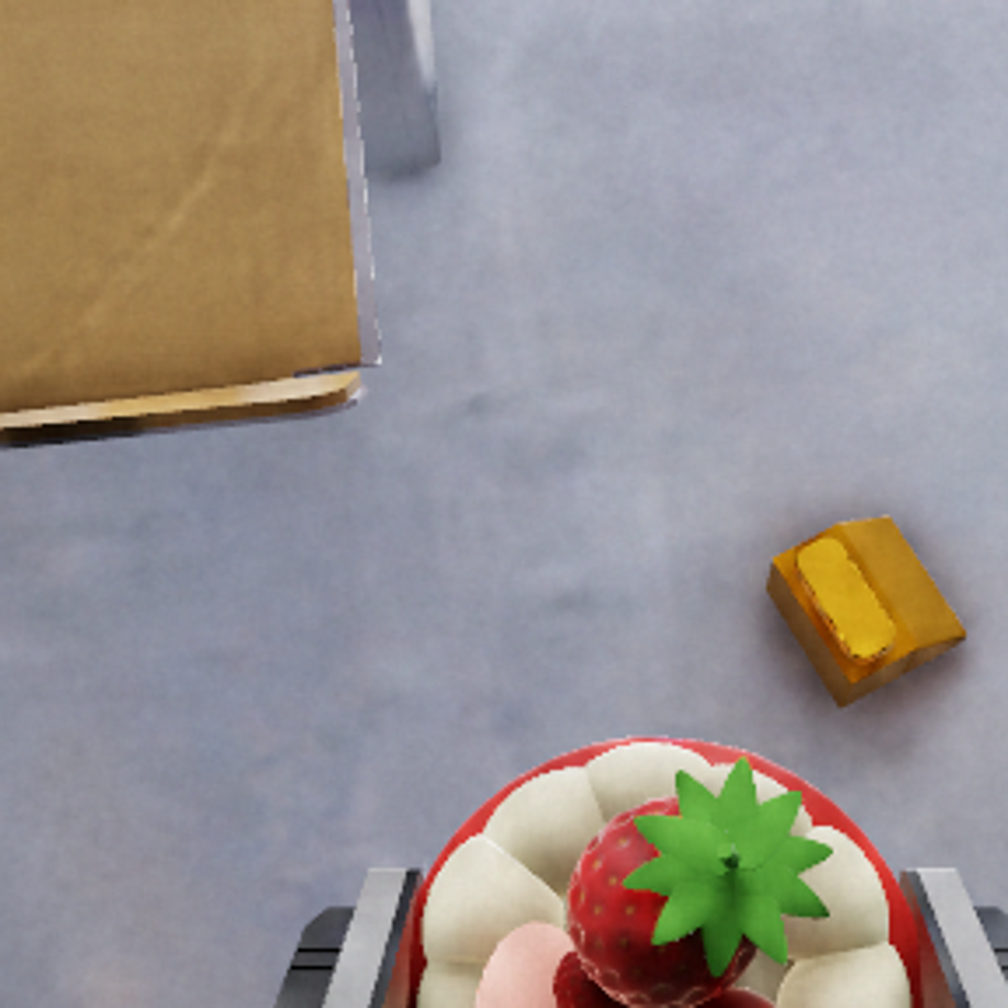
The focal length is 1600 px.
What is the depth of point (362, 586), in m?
0.354
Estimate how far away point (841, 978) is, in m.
0.183
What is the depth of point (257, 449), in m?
0.367
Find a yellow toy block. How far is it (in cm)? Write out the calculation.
Position in the image: (883, 607)
Opposite edges: (819, 535), (905, 675)
Size in pixels = sqrt((905 - 819)**2 + (675 - 535)**2) = 164 px
Actual size ~ 3.6 cm
Distance from the camera = focal length * actual size / size in pixels = 1600 * 3.6 / 164 = 35.1 cm
